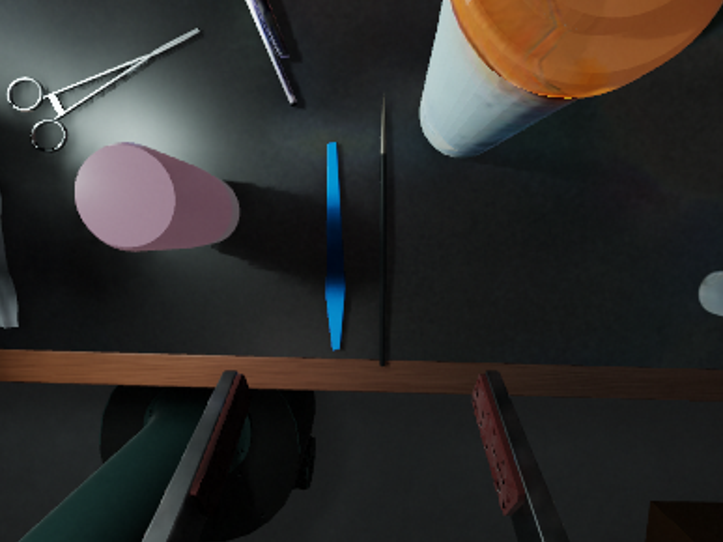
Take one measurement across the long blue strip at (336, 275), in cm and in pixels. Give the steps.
Real span ≈ 13.8 cm
Opposite edges: (336, 142), (336, 349)
Span in the image = 349 - 142 = 207 px
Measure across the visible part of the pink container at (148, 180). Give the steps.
Real span ≈ 4.7 cm
Opposite edges: (136, 252), (174, 157)
Span in the image = sqrt((174 - 136)^2 + (252 - 157)^2) = 102 px
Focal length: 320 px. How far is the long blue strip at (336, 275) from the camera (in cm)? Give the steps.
Depth = focal length * real span / span in the image = 320 * 13.8 / 207 = 21.3 cm
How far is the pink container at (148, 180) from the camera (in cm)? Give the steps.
Depth = focal length * real span / span in the image = 320 * 4.7 / 102 = 14.7 cm
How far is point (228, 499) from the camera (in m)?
0.773
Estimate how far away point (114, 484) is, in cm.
48.2
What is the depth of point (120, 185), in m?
0.140
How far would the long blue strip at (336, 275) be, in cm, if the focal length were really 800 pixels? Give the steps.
Depth = focal length * real span / span in the image = 800 * 13.8 / 207 = 53.3 cm
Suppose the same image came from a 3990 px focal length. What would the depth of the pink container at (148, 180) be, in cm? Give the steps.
Depth = focal length * real span / span in the image = 3990 * 4.7 / 102 = 183.9 cm
